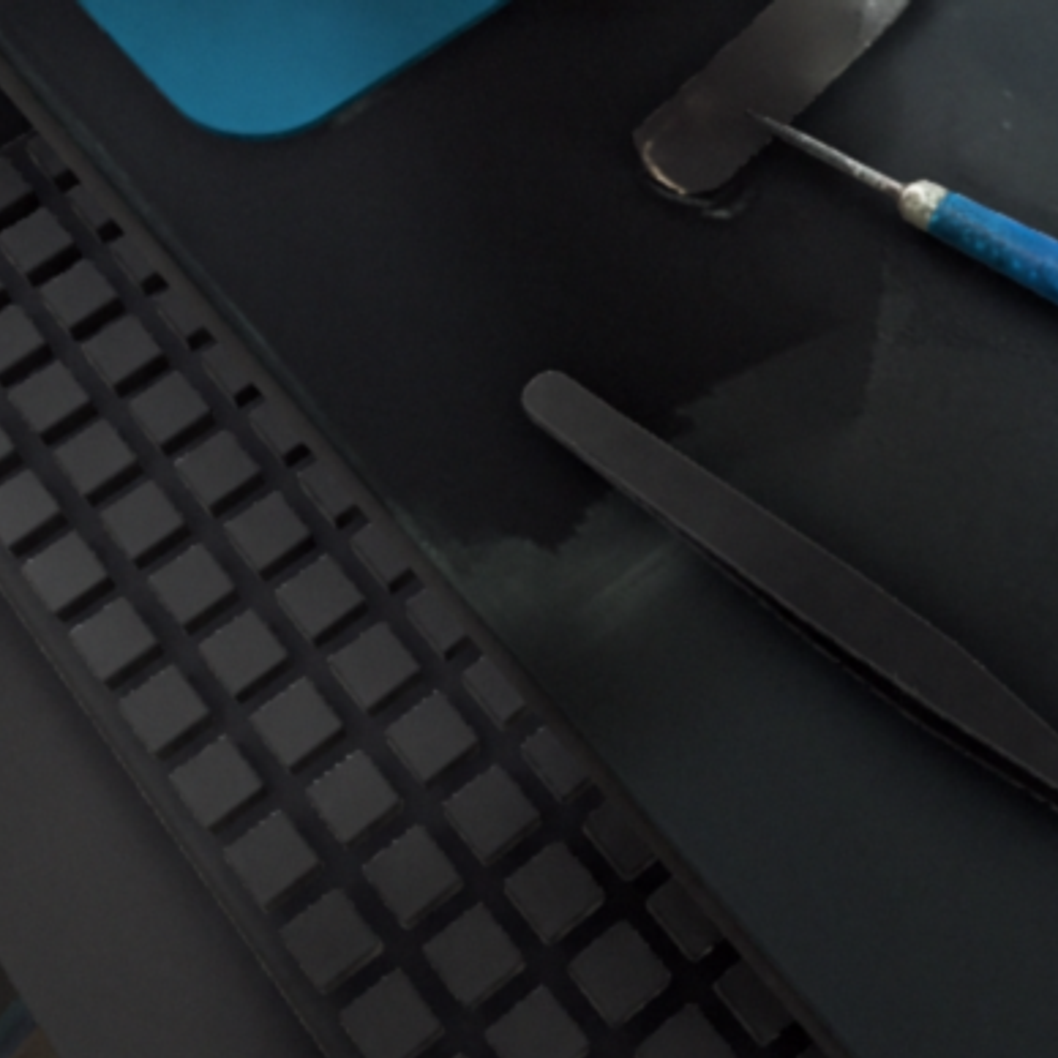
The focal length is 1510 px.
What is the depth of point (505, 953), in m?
0.276
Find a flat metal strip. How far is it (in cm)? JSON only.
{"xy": [693, 118], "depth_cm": 24.4}
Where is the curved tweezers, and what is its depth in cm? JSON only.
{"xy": [890, 633], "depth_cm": 19.9}
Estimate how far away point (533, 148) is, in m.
0.246
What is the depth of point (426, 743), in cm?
29.3
